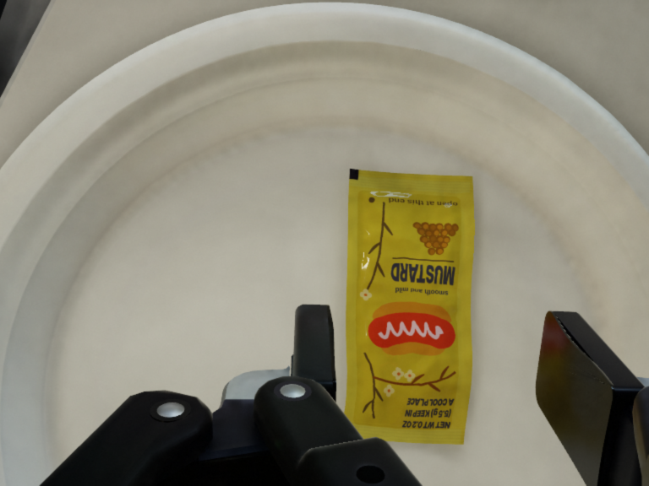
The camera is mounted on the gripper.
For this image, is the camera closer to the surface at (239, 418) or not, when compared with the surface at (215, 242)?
yes

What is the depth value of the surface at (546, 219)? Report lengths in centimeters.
about 24.2cm

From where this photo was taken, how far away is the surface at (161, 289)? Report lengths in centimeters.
about 23.1cm

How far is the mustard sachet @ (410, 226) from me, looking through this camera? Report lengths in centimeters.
about 23.4cm

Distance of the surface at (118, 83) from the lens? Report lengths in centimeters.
about 22.0cm

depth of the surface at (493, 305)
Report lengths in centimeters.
about 23.8cm

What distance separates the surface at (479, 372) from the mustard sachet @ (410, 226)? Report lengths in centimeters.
about 4.8cm

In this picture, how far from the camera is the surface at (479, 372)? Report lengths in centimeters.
about 23.4cm

